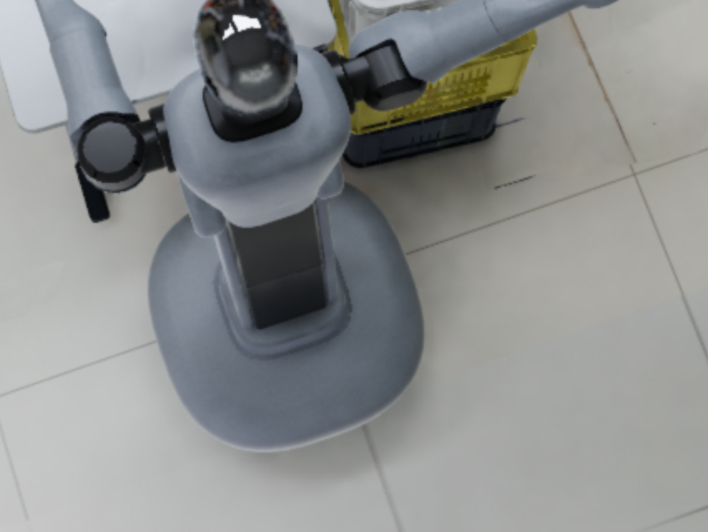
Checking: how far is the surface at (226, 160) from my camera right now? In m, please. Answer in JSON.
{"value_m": 2.32}
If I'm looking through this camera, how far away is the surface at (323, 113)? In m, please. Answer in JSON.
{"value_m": 2.34}
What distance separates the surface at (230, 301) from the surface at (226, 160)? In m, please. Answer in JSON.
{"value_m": 1.01}
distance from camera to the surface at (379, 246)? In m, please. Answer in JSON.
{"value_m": 3.42}
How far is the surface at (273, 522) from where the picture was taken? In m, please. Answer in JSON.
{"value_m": 3.54}
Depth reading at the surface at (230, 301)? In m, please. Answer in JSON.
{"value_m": 3.30}
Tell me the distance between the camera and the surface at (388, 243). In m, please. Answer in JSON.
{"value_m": 3.43}
